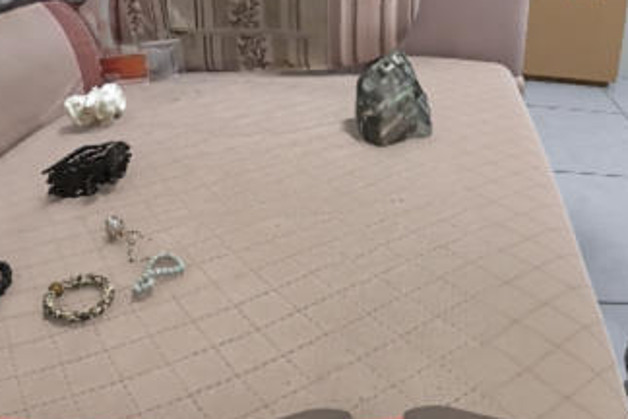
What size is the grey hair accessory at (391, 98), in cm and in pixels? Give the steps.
True size ≈ 9.3 cm
Edges: (354, 107), (422, 91)
Apparent size = sqrt((422 - 354)^2 + (107 - 91)^2) = 70 px
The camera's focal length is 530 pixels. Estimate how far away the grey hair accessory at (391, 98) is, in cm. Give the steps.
Depth = focal length * true size / apparent size = 530 * 9.3 / 70 = 70.4 cm
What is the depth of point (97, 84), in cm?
85.3
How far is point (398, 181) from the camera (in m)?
0.569
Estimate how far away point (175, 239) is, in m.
0.464
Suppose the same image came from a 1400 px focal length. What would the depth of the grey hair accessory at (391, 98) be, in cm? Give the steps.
Depth = focal length * true size / apparent size = 1400 * 9.3 / 70 = 186.0 cm
